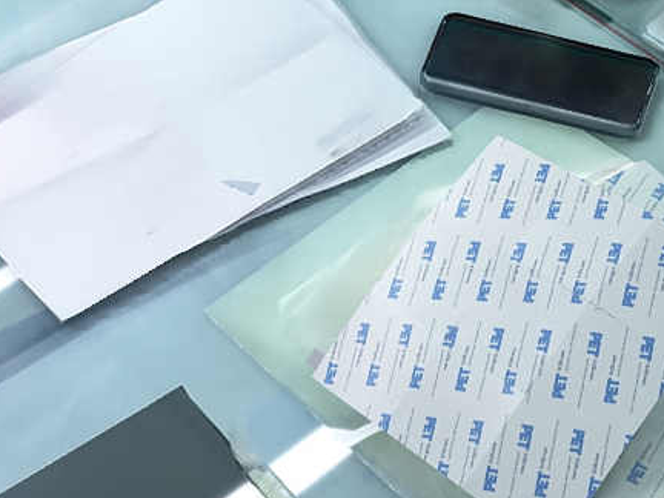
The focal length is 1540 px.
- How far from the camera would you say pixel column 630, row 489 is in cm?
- 80.4cm
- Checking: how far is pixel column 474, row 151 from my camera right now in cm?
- 105.2cm
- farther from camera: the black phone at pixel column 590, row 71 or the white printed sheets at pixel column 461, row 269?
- the black phone
